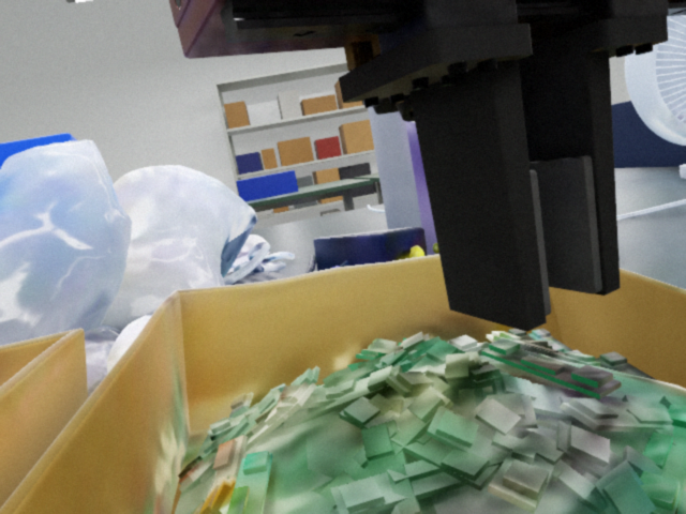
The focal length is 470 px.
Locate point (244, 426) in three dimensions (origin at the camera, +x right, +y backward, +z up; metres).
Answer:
(-0.036, -0.171, -0.062)

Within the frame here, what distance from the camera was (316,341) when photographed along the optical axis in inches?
9.45

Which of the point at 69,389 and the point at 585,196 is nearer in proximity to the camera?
the point at 585,196

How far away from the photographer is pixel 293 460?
131 millimetres

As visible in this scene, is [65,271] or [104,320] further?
[104,320]

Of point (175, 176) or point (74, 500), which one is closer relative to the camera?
point (74, 500)

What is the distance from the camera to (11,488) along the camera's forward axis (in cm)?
16.3

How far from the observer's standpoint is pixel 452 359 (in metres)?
0.130

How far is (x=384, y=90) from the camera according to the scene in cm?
11.0

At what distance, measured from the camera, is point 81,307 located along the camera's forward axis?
1.110ft

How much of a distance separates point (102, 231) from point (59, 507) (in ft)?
0.931

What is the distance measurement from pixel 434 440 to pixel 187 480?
94 mm

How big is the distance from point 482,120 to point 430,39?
2.5 centimetres

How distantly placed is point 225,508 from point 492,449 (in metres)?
0.071

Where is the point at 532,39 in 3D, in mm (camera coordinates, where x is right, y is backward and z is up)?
(50, -124, 58)

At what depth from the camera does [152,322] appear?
0.187m

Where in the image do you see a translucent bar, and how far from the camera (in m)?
(530, 363), 0.133 m

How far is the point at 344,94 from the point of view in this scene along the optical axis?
0.116m
